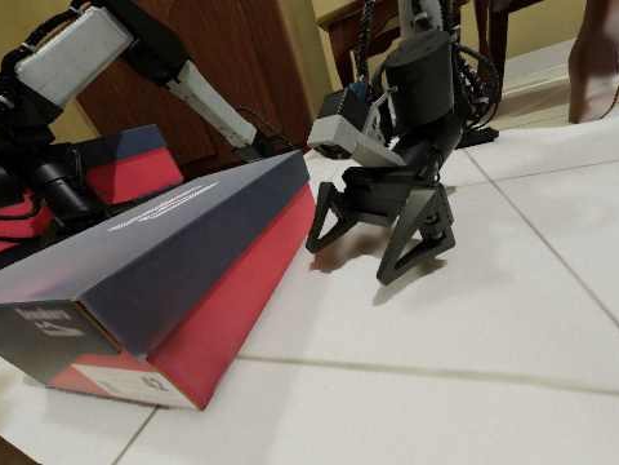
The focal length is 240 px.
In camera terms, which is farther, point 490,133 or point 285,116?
point 285,116

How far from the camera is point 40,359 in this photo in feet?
0.68

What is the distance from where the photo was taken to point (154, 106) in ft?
4.02

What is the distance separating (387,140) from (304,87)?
114.9 cm

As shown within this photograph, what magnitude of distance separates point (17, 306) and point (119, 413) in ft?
0.38

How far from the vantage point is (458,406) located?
12.6cm

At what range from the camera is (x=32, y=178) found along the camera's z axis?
34.0 cm

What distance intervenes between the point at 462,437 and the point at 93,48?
61.3cm

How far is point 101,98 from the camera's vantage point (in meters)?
1.30

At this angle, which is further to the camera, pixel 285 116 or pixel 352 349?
pixel 285 116

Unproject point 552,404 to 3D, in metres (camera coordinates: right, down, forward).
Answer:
(0.122, 0.086, 0.113)

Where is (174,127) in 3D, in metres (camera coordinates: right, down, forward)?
(-0.655, -0.516, 1.245)

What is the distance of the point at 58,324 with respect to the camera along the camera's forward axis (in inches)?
5.48

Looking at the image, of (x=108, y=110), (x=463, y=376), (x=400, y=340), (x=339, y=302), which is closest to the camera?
(x=463, y=376)

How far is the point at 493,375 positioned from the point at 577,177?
0.30 metres

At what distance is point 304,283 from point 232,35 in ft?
3.59

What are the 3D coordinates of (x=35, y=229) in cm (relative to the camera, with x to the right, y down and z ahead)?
(-43.0, -0.4, 41.4)

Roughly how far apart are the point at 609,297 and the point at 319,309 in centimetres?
20.4

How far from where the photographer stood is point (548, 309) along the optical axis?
0.15 meters

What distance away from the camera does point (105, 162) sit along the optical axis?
0.45 meters

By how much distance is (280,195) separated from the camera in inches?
11.92

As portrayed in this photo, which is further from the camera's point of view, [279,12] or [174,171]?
[279,12]

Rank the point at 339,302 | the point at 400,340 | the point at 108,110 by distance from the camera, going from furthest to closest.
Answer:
1. the point at 108,110
2. the point at 339,302
3. the point at 400,340
